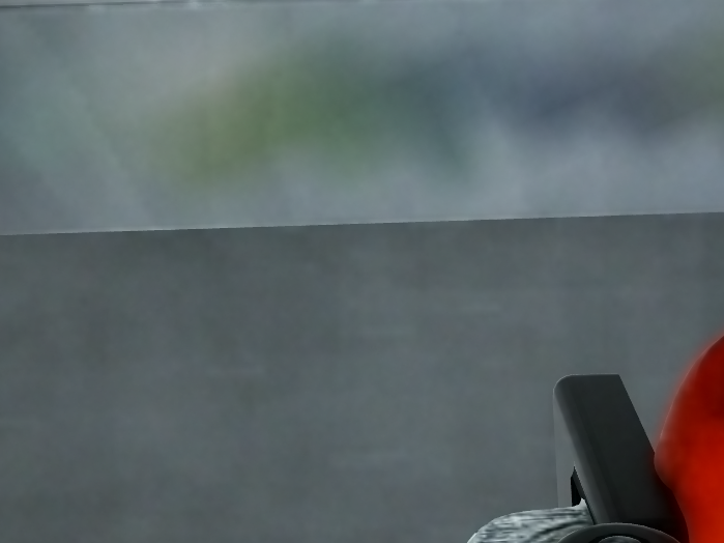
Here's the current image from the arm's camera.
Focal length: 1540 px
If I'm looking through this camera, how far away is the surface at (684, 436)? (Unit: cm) 13.4
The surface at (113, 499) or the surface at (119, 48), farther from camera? surface at (113, 499)
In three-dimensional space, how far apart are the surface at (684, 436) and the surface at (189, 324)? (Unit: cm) 14.6
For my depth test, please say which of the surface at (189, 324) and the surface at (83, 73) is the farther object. surface at (189, 324)
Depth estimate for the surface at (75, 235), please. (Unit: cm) 26.4
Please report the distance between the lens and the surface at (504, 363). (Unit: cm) 26.9
